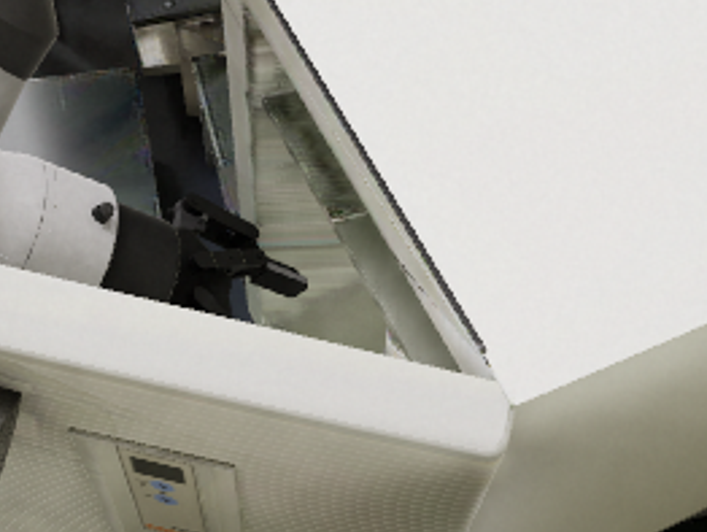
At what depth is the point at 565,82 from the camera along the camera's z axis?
63.5cm

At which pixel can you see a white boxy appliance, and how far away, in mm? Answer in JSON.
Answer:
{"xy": [651, 1], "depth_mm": 667}

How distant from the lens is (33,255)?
692 mm

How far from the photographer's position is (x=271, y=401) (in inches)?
21.26

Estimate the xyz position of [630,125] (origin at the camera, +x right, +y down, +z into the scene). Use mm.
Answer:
(145, -73, 620)

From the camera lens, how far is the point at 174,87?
1478mm

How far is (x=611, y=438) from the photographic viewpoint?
2.122 feet

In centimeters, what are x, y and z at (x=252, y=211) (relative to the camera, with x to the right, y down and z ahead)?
(-7.4, -3.9, 89.9)

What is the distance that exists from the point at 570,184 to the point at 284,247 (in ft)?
1.259

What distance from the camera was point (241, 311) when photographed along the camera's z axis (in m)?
1.309

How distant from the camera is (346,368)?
1.790 ft

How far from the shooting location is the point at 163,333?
1.817ft

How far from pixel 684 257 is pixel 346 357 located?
174 millimetres

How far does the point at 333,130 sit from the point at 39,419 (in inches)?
8.44
